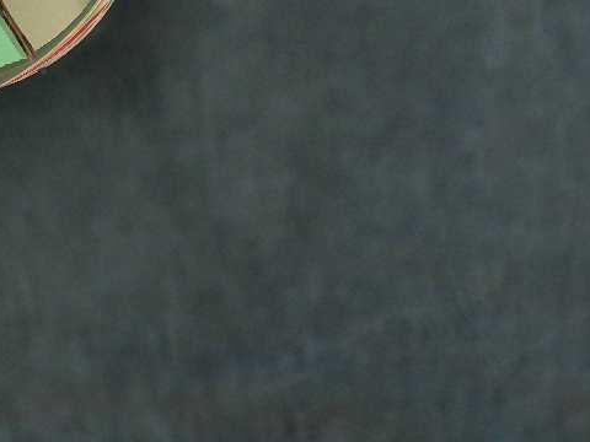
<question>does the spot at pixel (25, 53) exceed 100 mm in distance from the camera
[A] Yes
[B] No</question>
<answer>[A] Yes</answer>
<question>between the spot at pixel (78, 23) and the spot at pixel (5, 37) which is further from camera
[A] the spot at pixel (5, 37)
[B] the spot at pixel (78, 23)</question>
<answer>[A] the spot at pixel (5, 37)</answer>
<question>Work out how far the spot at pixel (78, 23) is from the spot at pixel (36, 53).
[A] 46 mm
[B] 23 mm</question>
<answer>[A] 46 mm</answer>
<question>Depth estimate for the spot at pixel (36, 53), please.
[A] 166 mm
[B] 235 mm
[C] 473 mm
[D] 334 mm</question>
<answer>[A] 166 mm</answer>
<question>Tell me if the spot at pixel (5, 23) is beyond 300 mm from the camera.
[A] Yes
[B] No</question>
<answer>[B] No</answer>
